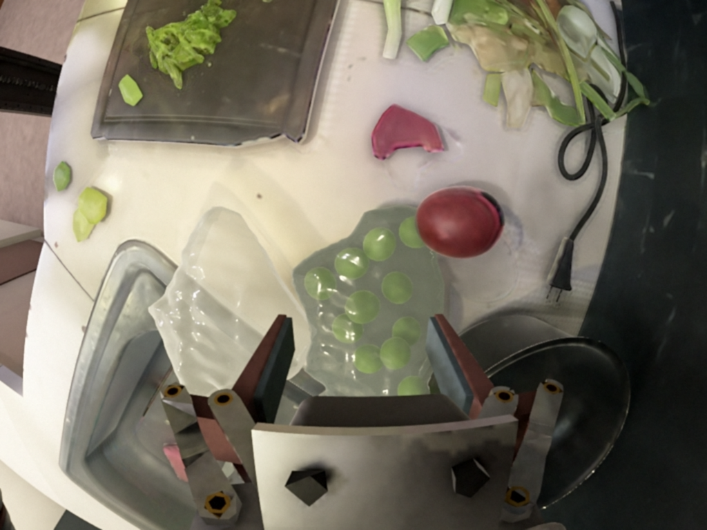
Query: Tell me the distance between the camera and the spot at pixel (585, 406).
Result: 23.4 cm
Query: Estimate the depth separation of the black power cord @ (561, 273) relative to the spot at pixel (172, 141).
Result: 4.4 cm
Query: Give me the direct distance from the spot at pixel (585, 406) to the green leaf scrap @ (552, 101).
Result: 30.0 cm
Query: depth check: the green leaf scrap @ (552, 101) beyond the spot at pixel (51, 96)?
Result: no
Query: What depth would a depth sensor at the camera report for the spot at pixel (538, 75)?
Result: 21.0 cm
Query: The spot at pixel (558, 352) vs the spot at pixel (152, 7), which is nearer the lens?
Result: the spot at pixel (152, 7)
Query: What's the range from the camera to the spot at pixel (603, 379)?
Result: 20.8 cm
